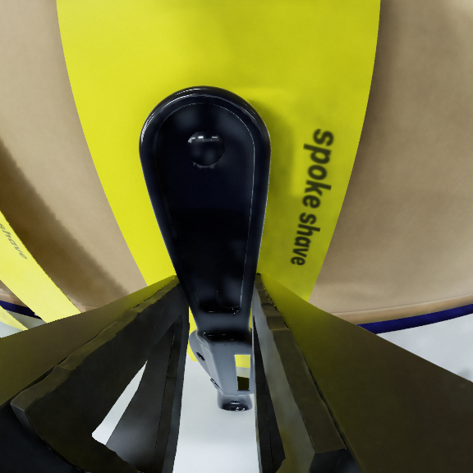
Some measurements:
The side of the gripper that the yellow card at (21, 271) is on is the left.
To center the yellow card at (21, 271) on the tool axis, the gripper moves 4.8 inches left and 0.6 inches down.
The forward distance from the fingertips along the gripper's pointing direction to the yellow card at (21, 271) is 0.9 inches.
